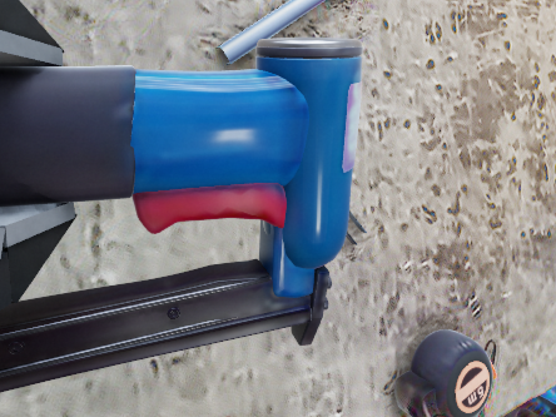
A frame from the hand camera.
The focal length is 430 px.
pre-approach end effector alignment for the black tape measure at (452, 358) (centimeters; count left and up as positive): -21.3, -17.6
gripper advance to level with the black tape measure at (452, 358) (centimeters): 17.5
